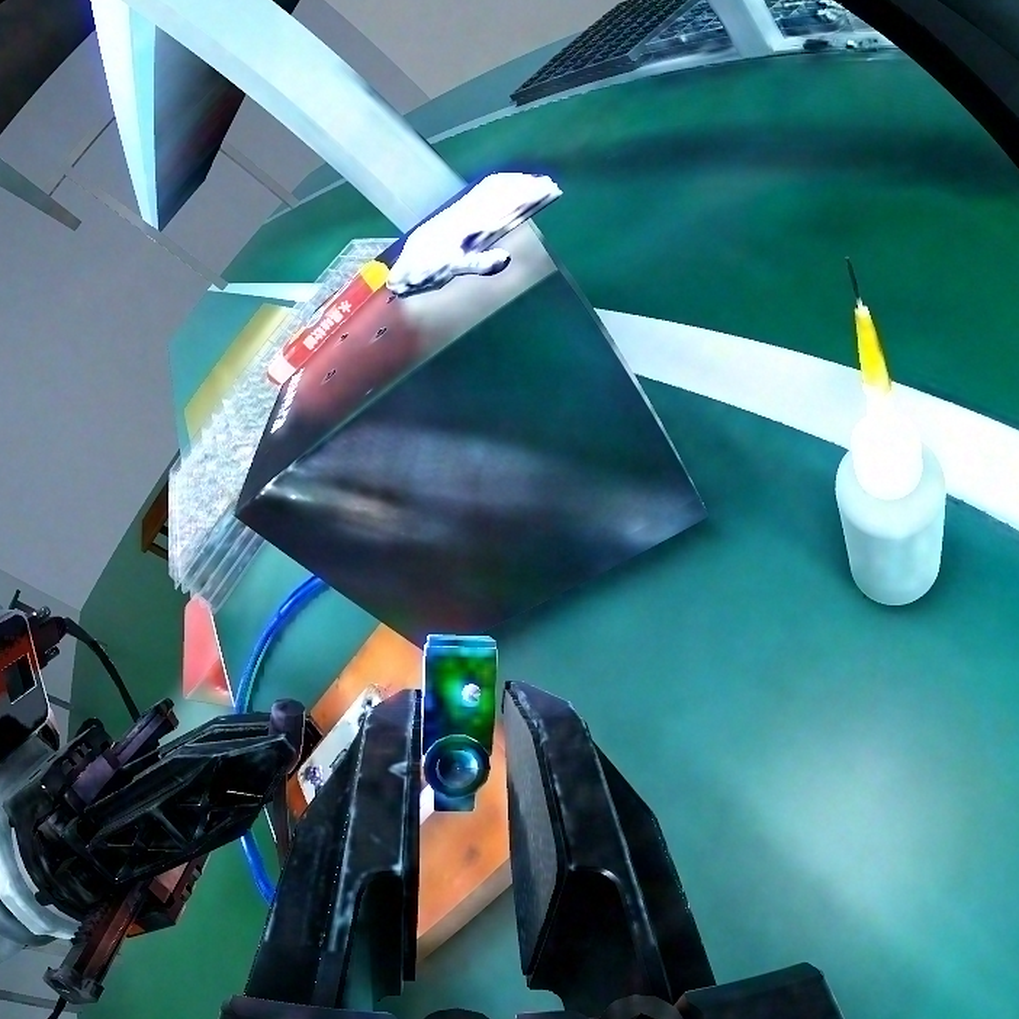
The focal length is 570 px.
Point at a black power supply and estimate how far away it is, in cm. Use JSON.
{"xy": [442, 449], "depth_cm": 18.5}
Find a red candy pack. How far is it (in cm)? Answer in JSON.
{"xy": [307, 338], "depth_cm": 26.2}
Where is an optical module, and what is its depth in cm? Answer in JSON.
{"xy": [466, 682], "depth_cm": 9.8}
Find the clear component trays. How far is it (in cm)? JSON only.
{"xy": [232, 547], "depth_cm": 51.0}
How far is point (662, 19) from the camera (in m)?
0.522
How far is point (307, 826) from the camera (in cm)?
6.2
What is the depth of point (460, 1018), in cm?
2.3
